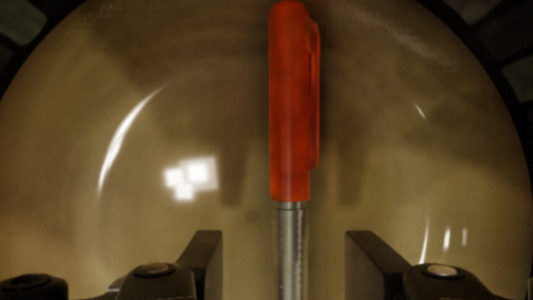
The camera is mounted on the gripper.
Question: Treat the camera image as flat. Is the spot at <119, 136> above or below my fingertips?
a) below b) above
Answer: b)

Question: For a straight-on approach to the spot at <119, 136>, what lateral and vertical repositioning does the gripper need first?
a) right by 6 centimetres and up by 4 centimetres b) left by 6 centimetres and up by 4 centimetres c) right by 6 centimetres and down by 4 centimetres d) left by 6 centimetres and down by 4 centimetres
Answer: b)

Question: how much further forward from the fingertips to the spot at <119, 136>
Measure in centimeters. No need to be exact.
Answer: 3 centimetres

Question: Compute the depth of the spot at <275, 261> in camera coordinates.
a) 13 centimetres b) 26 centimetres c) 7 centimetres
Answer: a)

